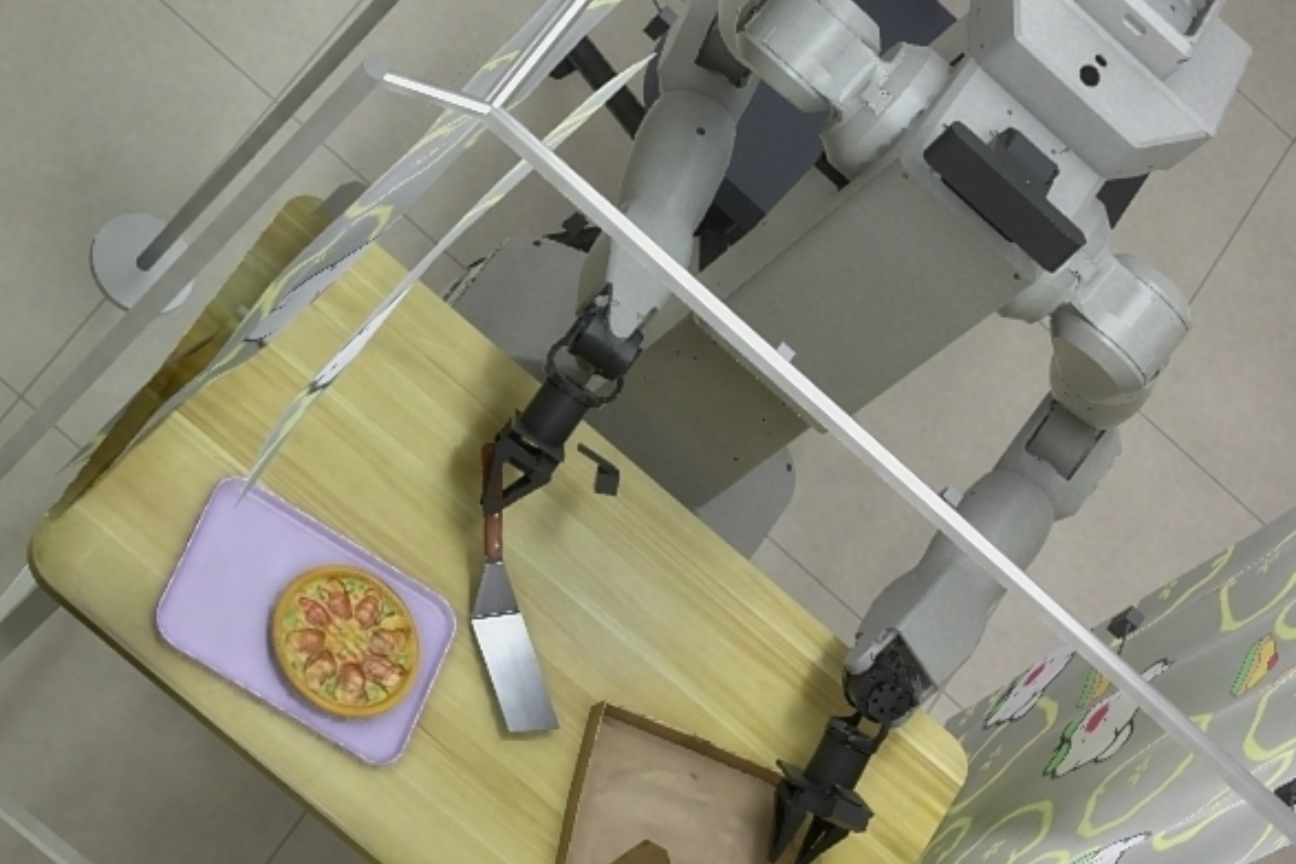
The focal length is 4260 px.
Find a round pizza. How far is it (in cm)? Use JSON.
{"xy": [373, 662], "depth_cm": 450.6}
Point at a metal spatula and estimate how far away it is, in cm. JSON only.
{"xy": [490, 607], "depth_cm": 459.4}
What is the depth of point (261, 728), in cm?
444.0
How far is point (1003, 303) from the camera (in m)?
4.248
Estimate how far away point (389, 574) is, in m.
4.570
